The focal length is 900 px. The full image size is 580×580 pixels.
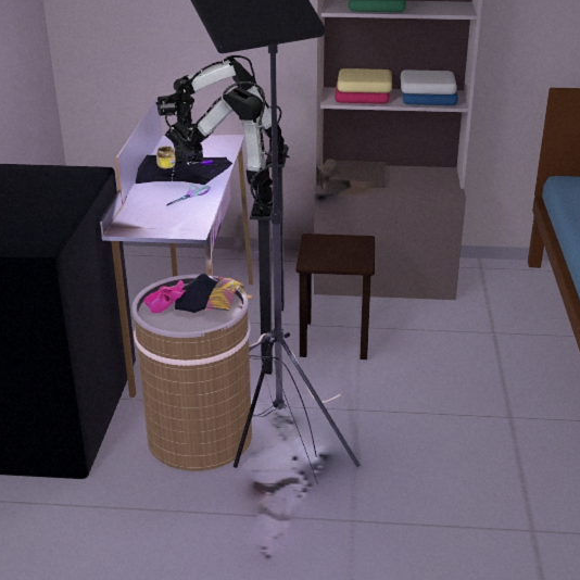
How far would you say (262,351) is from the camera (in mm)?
3718

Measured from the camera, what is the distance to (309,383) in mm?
3311

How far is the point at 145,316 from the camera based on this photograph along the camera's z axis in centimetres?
310.3

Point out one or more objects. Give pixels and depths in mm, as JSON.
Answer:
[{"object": "folded linen", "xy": [364, 77], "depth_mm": 3962}, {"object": "stool", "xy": [358, 254], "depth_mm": 3736}, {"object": "woven basket", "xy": [203, 395], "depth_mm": 3096}, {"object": "black fabric", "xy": [150, 174], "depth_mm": 3664}]

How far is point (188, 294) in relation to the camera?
312.0cm

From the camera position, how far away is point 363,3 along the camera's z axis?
12.250 ft

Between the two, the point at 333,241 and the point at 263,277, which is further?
the point at 333,241

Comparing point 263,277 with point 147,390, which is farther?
point 263,277

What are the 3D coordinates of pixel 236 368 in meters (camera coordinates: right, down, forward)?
(-0.186, 0.272, 3.127)

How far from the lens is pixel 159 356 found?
3.032m

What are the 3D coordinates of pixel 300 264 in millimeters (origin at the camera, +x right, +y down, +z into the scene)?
(42, -104, 3667)

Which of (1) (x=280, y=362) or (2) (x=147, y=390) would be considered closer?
(2) (x=147, y=390)

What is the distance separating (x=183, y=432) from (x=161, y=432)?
94mm

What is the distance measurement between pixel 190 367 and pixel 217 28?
43.37 inches

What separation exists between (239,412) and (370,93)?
5.147 ft

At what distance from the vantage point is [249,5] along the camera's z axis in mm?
2783

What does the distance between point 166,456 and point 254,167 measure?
1095mm

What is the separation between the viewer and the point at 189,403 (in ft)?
10.189
